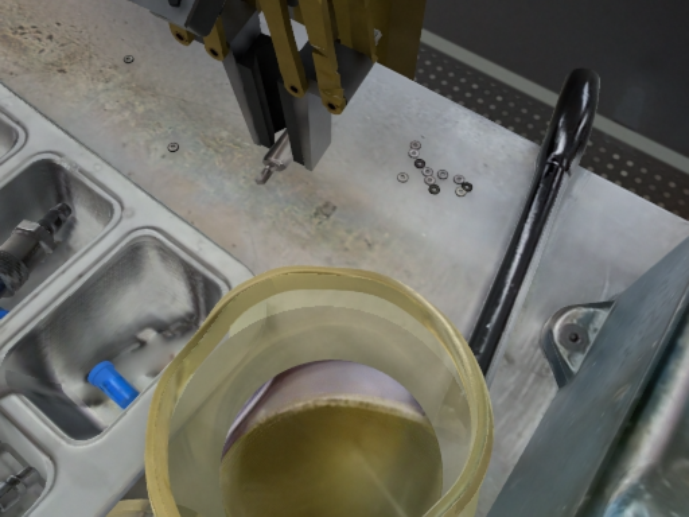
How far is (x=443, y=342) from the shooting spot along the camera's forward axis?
23.1cm

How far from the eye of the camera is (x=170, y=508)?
0.21 meters

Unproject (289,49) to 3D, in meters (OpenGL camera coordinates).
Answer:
(-0.021, 0.080, -0.235)

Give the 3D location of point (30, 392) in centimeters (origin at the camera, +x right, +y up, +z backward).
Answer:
(-14.8, -6.3, -28.8)

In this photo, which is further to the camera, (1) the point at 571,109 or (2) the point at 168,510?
(1) the point at 571,109

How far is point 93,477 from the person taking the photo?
261mm

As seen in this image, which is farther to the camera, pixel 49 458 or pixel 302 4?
pixel 49 458

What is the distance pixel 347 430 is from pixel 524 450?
8.9 cm

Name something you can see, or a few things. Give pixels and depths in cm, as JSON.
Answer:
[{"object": "steel injector", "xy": [280, 148], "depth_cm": 32.6}, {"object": "black handle", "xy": [487, 343], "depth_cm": 30.9}, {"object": "blue plastic cap", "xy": [119, 384], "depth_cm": 30.3}]

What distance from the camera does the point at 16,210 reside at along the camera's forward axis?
34.0 cm

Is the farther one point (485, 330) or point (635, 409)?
point (485, 330)

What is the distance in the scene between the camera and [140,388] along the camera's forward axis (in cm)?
31.4

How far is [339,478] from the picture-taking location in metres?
0.28

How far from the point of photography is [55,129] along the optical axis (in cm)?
34.7

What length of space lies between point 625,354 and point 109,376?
0.24 m

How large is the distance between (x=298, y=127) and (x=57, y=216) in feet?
0.51

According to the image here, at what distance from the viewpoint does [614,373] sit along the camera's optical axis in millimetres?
238

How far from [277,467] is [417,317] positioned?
0.11 metres
